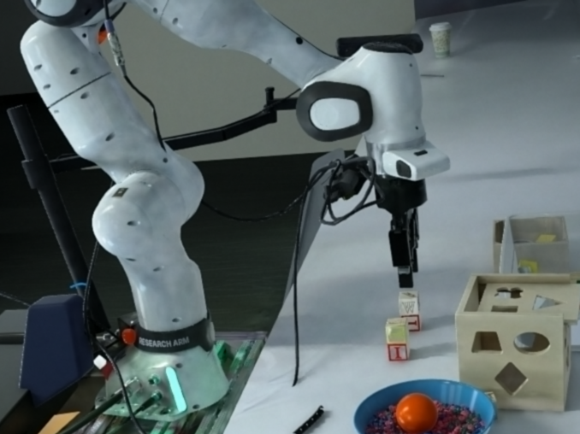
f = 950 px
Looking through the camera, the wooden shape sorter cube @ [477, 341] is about 4.5 feet away.
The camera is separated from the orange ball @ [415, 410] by 3.9 feet.
